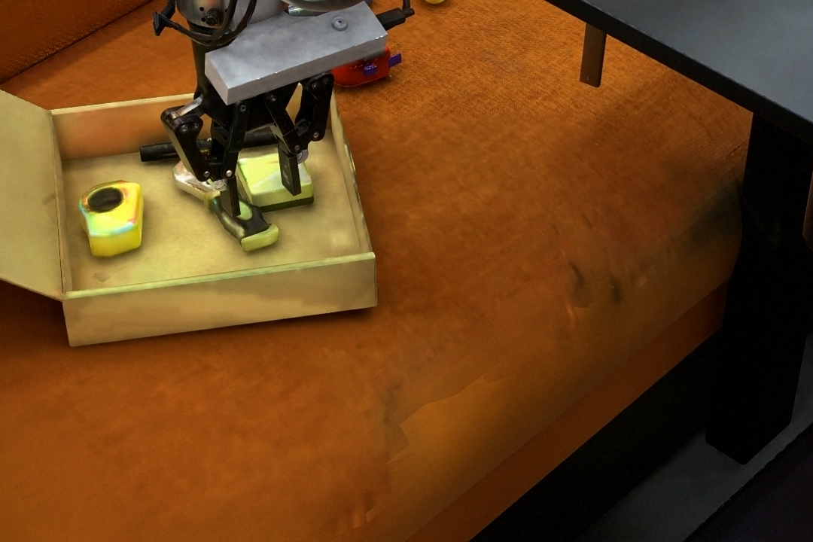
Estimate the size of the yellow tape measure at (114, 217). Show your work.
Actual size ≈ 5.0 cm
Endpoints: (81, 223), (142, 213)
Size in pixels = √((142 − 81)² + (223 − 213)²) = 62 px
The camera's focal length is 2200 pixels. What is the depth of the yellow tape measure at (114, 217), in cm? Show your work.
Distance = focal length × actual size / size in pixels = 2200 × 5.0 / 62 = 177.4 cm
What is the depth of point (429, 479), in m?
1.73
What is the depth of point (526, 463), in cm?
192.2
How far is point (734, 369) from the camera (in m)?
2.07
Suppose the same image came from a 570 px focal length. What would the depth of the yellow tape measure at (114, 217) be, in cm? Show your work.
Distance = focal length × actual size / size in pixels = 570 × 5.0 / 62 = 46.0 cm
